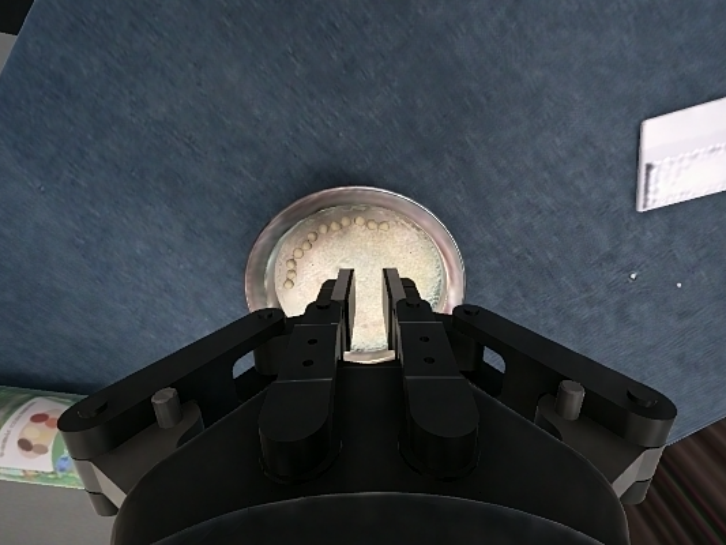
Q1. what's the real distance the white folding stand at (698, 168) to point (290, 218)
Use mm. Say it as you would aloud.
A1. Two hundred fifty-six millimetres.

Q2. Compute the depth of the bowl at (266, 245) in camera coordinates. Use mm. Say it as you would aloud.
A2. One hundred ninety-six millimetres.

Q3. From where this photo was taken, how far away is the white folding stand at (698, 168), in mm? Say it as you would aloud.
A3. Two hundred six millimetres.

Q4. I'm trying to figure out if point (488, 71) or point (236, 235) is closer to the camera. Which?
A4. Point (488, 71).

Q5. From where this photo was taken, how far away is point (109, 211), in mm? Say it as you would aloud.
A5. Two hundred thirty-two millimetres.

